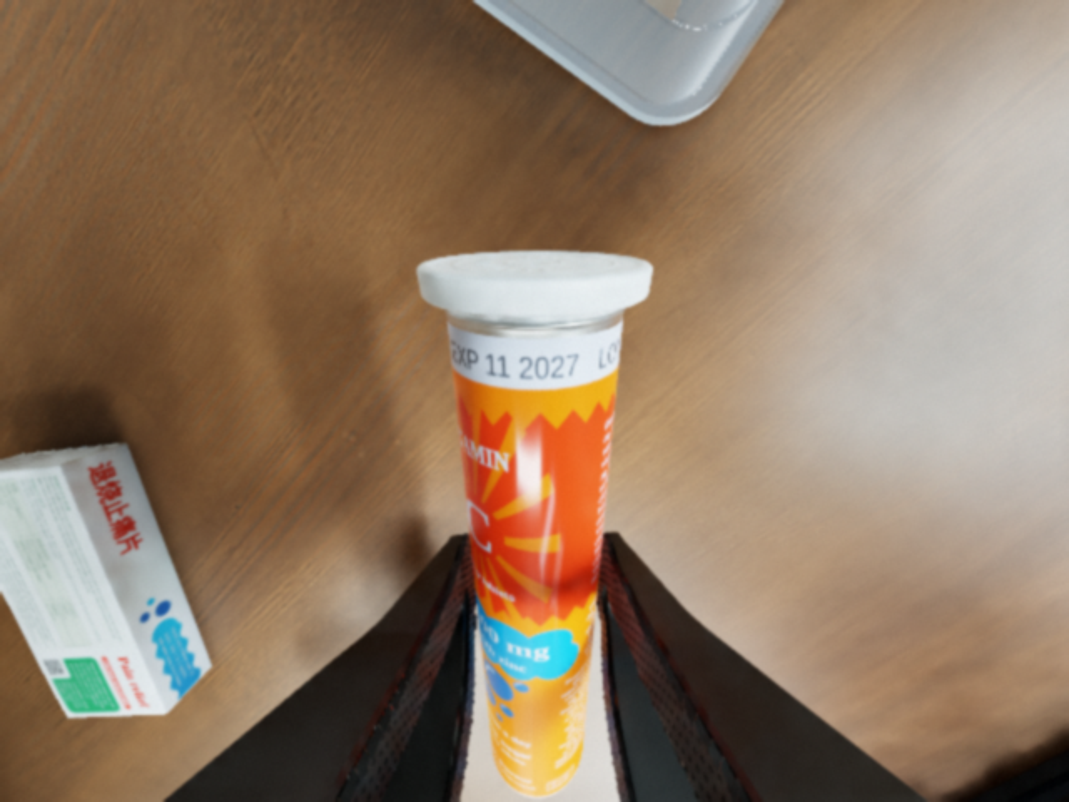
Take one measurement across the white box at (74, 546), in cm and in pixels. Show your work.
Real size ≈ 12.3 cm
Edge pixels: (39, 453), (139, 714)
Size in the image = √((139 - 39)² + (714 - 453)²) = 280 px
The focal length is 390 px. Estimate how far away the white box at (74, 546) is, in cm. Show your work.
Distance from the camera = focal length × real size / size in the image = 390 × 12.3 / 280 = 17.1 cm
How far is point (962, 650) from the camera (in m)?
0.17
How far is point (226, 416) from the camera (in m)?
0.17
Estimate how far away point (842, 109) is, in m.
0.13
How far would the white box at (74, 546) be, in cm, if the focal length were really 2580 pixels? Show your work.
Distance from the camera = focal length × real size / size in the image = 2580 × 12.3 / 280 = 113.3 cm
